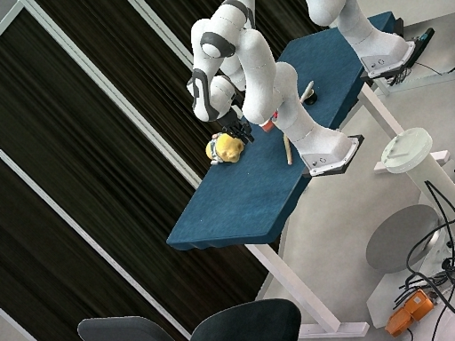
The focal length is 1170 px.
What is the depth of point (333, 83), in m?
4.65
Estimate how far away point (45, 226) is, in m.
4.45
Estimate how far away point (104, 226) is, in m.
4.66
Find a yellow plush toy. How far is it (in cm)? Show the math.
Location: (225, 147)
Edges: (222, 133), (226, 161)
Apparent size = sqrt((226 - 222)^2 + (161 - 133)^2) = 28 px
Physical size: about 11.4 cm
Depth = focal length * physical size / apparent size = 1170 * 11.4 / 28 = 476.4 cm
